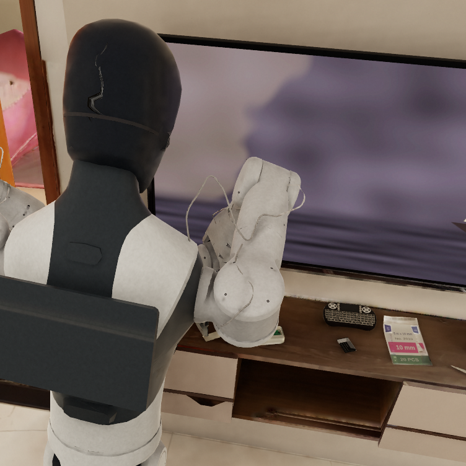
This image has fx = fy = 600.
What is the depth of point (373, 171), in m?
1.37
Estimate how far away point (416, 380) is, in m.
1.54
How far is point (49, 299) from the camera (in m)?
0.87
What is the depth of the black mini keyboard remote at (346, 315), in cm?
166.7
